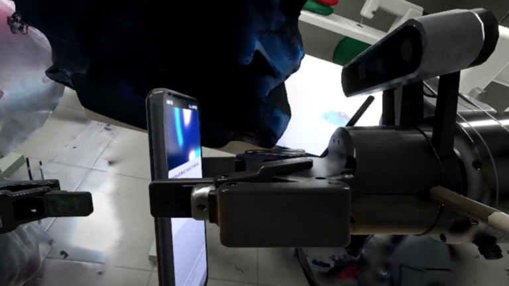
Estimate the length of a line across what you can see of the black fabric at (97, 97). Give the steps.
Real span: about 4.1 cm
Endpoints: (93, 111), (104, 81)
Span in pixels = sqrt((104 - 93)^2 + (111 - 81)^2) = 32 px
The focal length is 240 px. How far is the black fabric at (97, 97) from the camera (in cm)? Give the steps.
Depth = focal length * real span / span in pixels = 240 * 4.1 / 32 = 30.7 cm
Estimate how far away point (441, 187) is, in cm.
12.8
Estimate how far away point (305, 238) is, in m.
0.104
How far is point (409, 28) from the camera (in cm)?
11.3
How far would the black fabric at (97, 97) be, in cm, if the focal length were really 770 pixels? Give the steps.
Depth = focal length * real span / span in pixels = 770 * 4.1 / 32 = 98.7 cm
